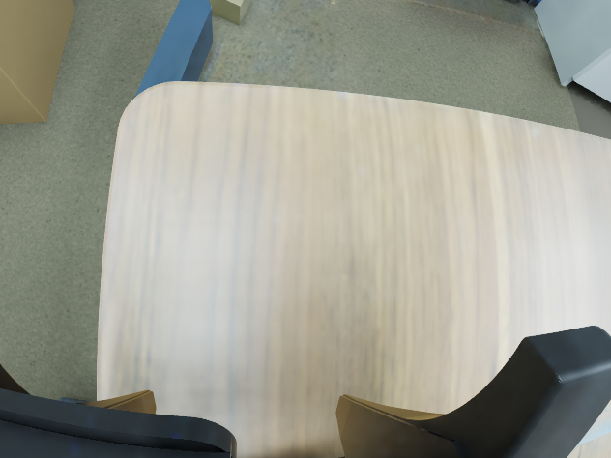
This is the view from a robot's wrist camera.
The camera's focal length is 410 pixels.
Prompt: Check whether the point at [354, 193] lies at a greater depth than the blue slab at [186, 55]. Reply YES or NO.
Response: NO

Prompt: Is it the point at [76, 128] or the point at [266, 379] that's farther from the camera?
Response: The point at [76, 128]

Prompt: Say the depth of the point at [47, 372].
Response: About 89.1 cm

Prompt: Quick one: depth of the point at [392, 102]?
Response: About 22.6 cm

Prompt: Which is nearest the camera out of the point at [83, 189] and the point at [271, 94]?
Response: The point at [271, 94]

Prompt: Can you estimate how far the point at [392, 102] is from the blue slab at [186, 55]?
Response: About 78.6 cm

Prompt: If you stretched a string from the point at [266, 379] straight to the point at [271, 94], how long would it be?
Response: About 14.8 cm

